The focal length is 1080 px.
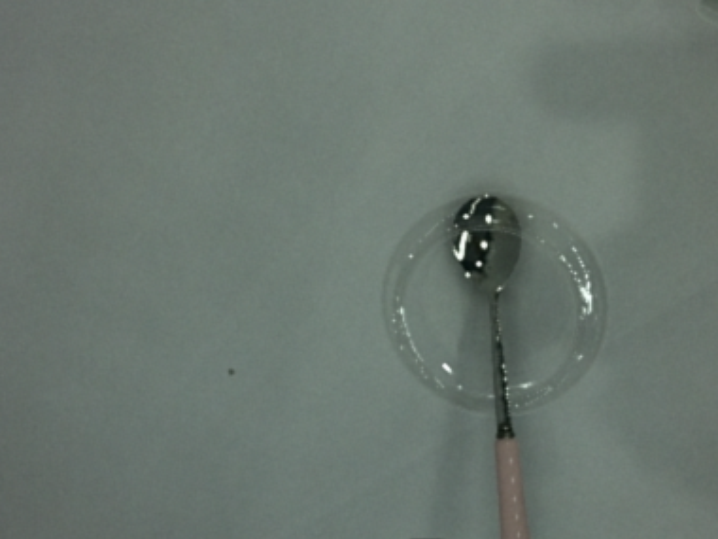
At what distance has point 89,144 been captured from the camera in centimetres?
45.9

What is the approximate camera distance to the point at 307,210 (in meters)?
0.44

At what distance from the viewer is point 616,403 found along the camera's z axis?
424 mm

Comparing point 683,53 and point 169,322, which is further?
point 169,322

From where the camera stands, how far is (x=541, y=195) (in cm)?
41.5

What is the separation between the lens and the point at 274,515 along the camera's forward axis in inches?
18.64

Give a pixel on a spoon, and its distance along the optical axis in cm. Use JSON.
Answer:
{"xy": [480, 258], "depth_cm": 41.9}

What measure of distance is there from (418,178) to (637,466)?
146 mm

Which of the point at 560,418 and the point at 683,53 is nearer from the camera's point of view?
the point at 683,53

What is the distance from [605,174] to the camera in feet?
1.33

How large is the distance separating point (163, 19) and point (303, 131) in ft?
0.23

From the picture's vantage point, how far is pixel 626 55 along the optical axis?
39.6 cm

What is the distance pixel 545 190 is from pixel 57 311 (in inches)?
8.53

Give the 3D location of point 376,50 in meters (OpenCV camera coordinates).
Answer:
(0.007, -0.084, 0.420)

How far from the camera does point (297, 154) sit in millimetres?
437

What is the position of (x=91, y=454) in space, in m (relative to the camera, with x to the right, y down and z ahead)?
(-0.118, 0.083, 0.490)
